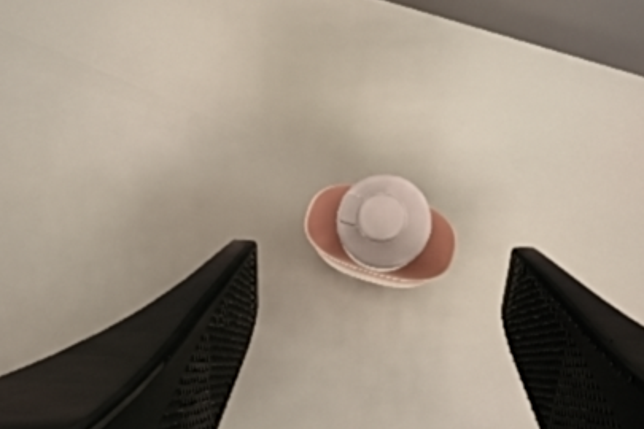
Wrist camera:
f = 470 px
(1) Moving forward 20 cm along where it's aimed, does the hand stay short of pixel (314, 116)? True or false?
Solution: false
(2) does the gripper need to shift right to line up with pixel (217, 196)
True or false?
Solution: false
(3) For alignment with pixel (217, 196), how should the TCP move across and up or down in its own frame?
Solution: left 0.08 m / down 0.03 m
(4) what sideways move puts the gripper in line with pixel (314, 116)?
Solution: left 0.03 m
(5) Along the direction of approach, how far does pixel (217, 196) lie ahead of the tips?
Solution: 0.11 m
